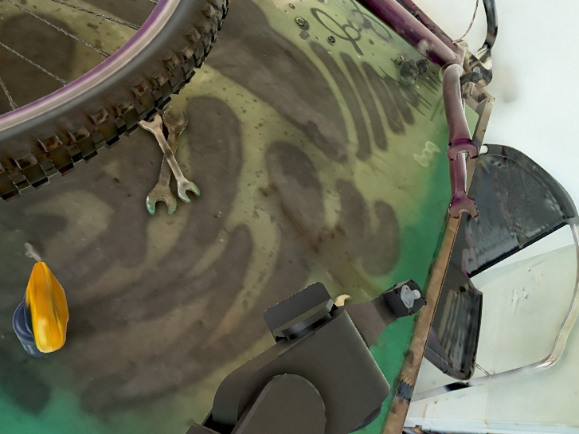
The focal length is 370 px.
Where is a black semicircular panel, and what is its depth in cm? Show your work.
Position in the image: (505, 215)
Edge pixels: (487, 383), (545, 170)
Apparent size = sqrt((545 - 487)^2 + (383 - 170)^2) = 221 px
True size ≈ 63.7 cm
Depth = focal length * true size / apparent size = 370 * 63.7 / 221 = 106.6 cm
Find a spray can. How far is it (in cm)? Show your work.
Position in the image: (42, 333)
Edge pixels: (22, 302), (67, 321)
Apparent size = sqrt((67 - 22)^2 + (321 - 302)^2) = 49 px
True size ≈ 3.4 cm
Depth = focal length * true size / apparent size = 370 * 3.4 / 49 = 25.7 cm
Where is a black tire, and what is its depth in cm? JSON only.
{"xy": [182, 20], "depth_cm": 32.9}
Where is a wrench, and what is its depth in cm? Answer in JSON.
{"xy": [155, 195], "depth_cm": 44.8}
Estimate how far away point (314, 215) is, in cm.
54.1
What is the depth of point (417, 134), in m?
0.74
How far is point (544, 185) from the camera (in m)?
1.10
